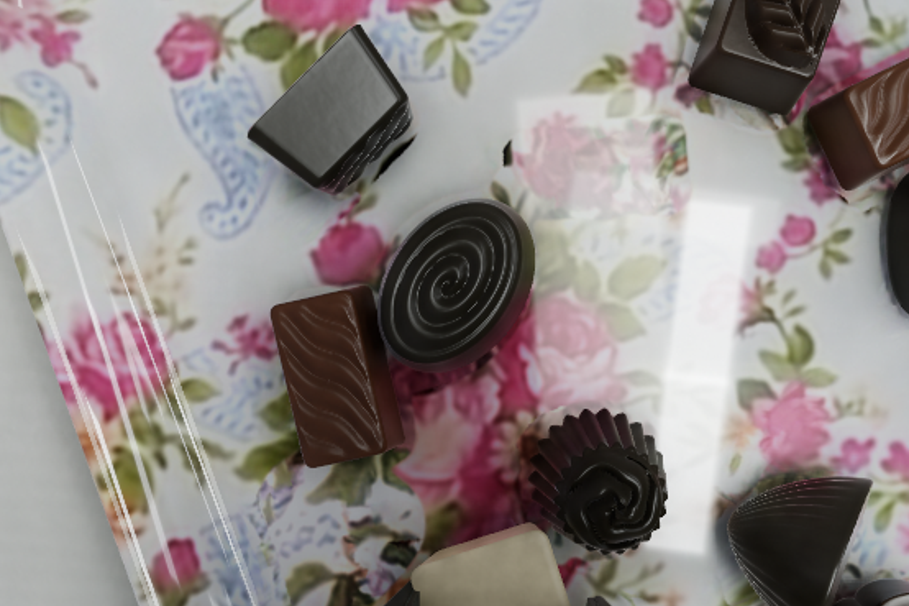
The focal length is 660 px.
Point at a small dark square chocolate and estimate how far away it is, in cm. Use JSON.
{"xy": [755, 28], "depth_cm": 12.0}
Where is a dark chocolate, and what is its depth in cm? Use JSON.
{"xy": [351, 76], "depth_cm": 11.3}
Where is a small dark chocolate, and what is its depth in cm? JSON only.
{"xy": [785, 526], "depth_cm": 12.1}
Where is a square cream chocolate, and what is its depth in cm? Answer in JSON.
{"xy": [497, 598], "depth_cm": 12.6}
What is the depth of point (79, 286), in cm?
13.4
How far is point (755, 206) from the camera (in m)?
0.138
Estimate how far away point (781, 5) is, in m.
0.117
